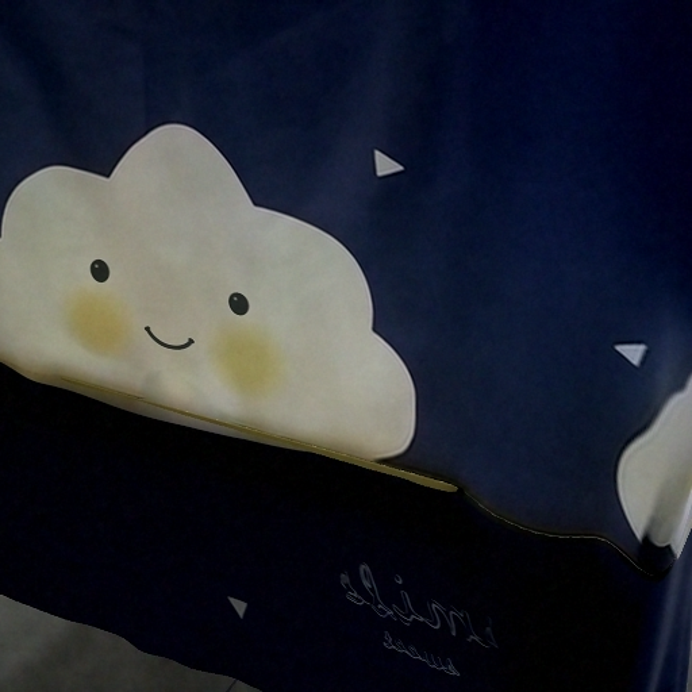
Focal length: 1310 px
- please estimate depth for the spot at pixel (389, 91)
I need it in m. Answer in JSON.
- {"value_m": 0.93}
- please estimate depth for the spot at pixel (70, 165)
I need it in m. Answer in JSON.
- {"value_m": 1.08}
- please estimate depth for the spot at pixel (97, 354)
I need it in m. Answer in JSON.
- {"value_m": 1.17}
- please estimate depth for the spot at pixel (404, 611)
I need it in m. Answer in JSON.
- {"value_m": 1.15}
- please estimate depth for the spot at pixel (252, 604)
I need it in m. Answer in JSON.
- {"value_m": 1.23}
